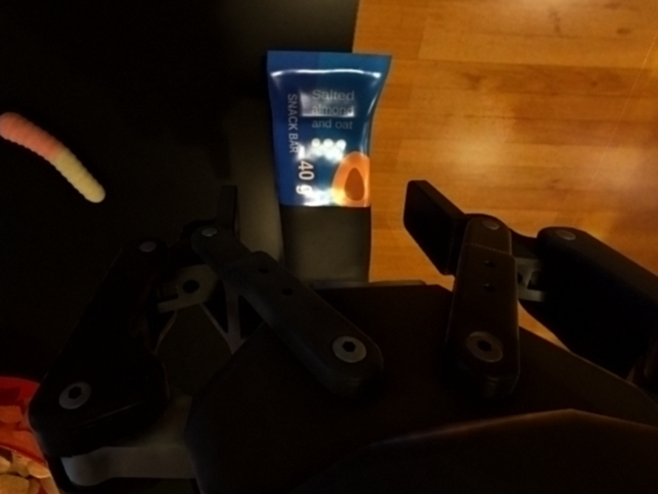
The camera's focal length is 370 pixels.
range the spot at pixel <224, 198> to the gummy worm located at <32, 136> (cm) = 8.9
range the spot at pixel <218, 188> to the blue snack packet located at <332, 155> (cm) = 5.7
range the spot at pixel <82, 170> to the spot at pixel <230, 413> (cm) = 13.6
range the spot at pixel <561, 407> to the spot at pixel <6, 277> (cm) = 23.2
